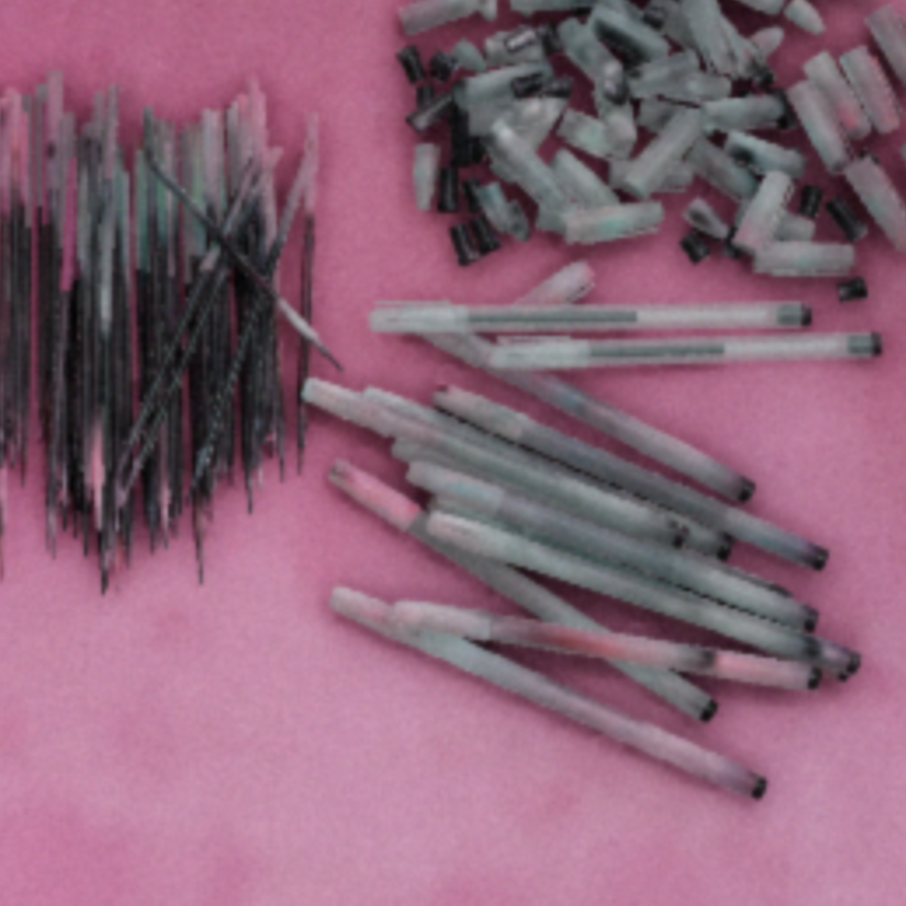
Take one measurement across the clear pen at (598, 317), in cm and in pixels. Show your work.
Actual size ≈ 12.1 cm
Edge pixels: (469, 319), (800, 314)
Size in the image = √((800 - 469)² + (319 - 314)²) = 331 px
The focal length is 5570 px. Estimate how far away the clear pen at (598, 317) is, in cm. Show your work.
Depth = focal length × actual size / size in the image = 5570 × 12.1 / 331 = 203.6 cm
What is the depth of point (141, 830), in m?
2.009
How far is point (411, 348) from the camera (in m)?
2.040
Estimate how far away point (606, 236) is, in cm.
202.9
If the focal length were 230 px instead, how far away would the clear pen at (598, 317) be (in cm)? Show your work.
Depth = focal length × actual size / size in the image = 230 × 12.1 / 331 = 8.4 cm
